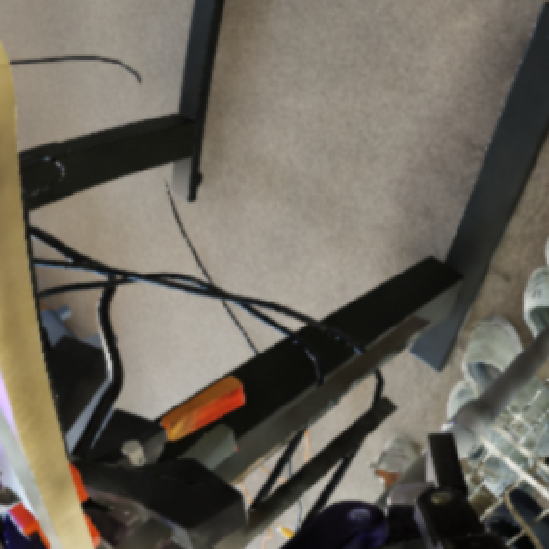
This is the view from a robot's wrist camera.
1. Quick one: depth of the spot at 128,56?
Roughly 154.7 cm from the viewpoint.
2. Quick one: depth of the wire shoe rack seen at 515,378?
Roughly 42.2 cm from the viewpoint.
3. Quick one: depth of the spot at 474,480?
Roughly 114.5 cm from the viewpoint.
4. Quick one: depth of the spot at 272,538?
Roughly 193.5 cm from the viewpoint.
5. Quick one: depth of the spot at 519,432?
Roughly 93.4 cm from the viewpoint.
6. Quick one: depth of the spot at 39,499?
Roughly 28.4 cm from the viewpoint.
